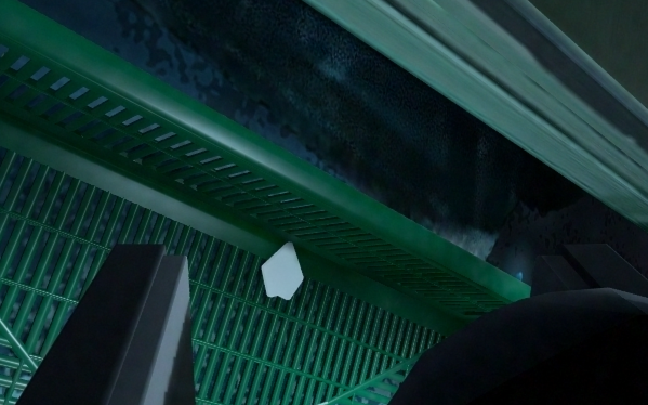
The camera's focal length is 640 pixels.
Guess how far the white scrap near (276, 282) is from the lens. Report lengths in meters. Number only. 0.305
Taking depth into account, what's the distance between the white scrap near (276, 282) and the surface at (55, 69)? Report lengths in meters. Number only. 0.153
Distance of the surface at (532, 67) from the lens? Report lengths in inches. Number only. 8.6
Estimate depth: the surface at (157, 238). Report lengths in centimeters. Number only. 26.8
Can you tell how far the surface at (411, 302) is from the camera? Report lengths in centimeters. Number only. 37.0
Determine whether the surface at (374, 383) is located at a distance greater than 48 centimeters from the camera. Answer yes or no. No.
